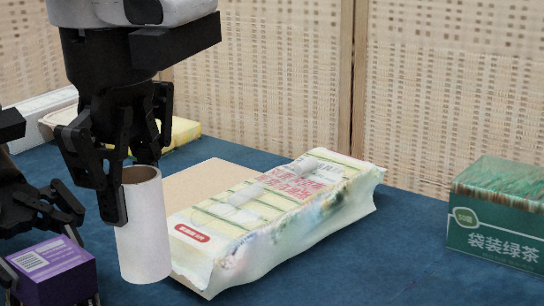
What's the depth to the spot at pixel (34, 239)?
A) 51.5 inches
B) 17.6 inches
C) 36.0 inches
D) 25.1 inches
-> C
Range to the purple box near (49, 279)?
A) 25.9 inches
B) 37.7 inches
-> A
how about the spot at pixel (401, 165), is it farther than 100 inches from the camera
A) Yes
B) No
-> B
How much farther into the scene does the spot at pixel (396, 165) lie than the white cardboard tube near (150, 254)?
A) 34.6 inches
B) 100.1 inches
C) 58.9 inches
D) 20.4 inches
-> A
